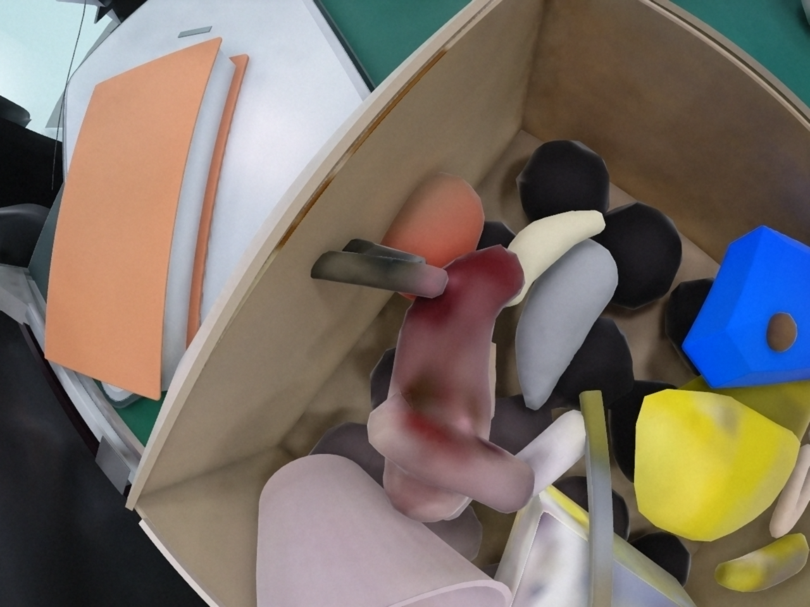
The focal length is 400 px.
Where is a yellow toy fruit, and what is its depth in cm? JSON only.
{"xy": [739, 575], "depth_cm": 9.0}
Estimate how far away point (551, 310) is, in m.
0.143
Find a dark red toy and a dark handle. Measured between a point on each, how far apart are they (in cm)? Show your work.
Dark red toy: at (431, 429), depth ≈ 10.6 cm
Dark handle: at (355, 255), depth ≈ 12.2 cm
Difference across the image ≈ 5.5 cm
Depth difference = 12.2 − 10.6 = 1.6 cm
Distance = √(difference across the image² + depth difference²) = √(5.5² + 1.6²) = 5.7 cm
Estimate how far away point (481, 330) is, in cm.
12.4
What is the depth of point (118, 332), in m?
0.208
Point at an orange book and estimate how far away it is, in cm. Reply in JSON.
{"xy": [159, 198], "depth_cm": 20.5}
